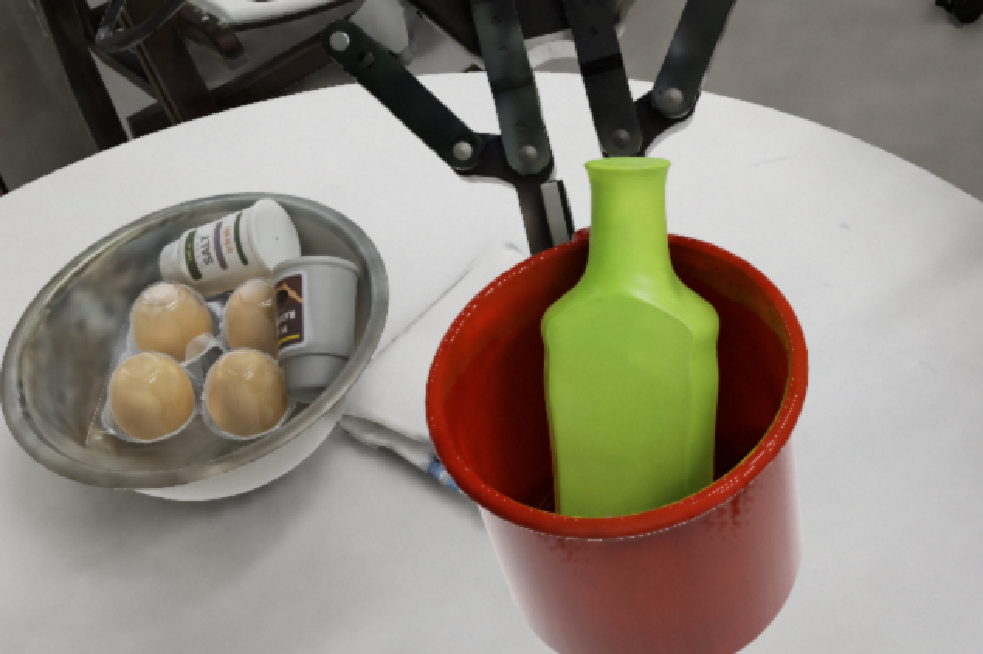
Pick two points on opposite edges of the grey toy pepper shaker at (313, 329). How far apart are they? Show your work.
Actual size ≈ 3.8 cm
Opposite edges: (276, 329), (353, 329)
Size in pixels = 353 - 276 = 77 px
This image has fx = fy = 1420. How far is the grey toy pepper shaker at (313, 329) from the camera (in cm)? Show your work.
Depth = focal length × actual size / size in pixels = 1420 × 3.8 / 77 = 70.1 cm
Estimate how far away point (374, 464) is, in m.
0.739
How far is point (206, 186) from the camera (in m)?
0.920
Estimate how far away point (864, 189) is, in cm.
83.4
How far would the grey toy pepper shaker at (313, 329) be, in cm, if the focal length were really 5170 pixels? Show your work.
Depth = focal length × actual size / size in pixels = 5170 × 3.8 / 77 = 255.1 cm
